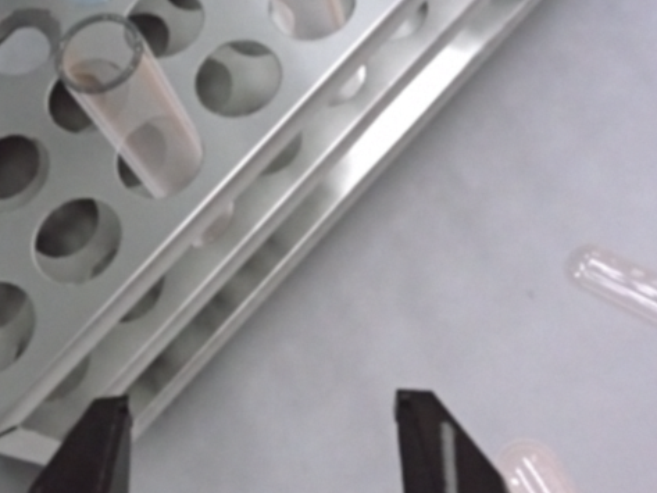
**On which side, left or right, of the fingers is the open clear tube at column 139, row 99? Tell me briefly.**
Confirmed: left.

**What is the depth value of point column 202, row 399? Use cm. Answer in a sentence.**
The camera is 22.5 centimeters from point column 202, row 399.

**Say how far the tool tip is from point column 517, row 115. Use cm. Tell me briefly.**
15.4 centimeters in a straight line.

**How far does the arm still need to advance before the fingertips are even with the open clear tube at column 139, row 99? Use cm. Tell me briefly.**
4.8 centimeters more.

